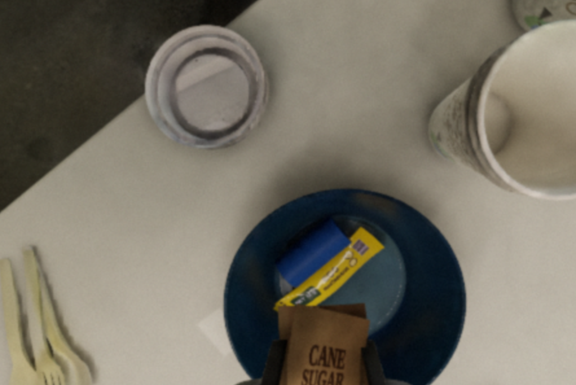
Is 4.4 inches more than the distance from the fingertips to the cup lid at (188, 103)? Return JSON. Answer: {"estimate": false}
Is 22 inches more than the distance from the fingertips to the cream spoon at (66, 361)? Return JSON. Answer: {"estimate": true}
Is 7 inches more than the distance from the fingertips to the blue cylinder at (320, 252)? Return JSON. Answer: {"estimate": true}
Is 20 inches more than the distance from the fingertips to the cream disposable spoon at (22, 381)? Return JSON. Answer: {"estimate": true}
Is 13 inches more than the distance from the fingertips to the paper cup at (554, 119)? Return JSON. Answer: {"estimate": true}
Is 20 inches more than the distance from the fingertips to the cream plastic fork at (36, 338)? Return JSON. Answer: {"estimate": true}
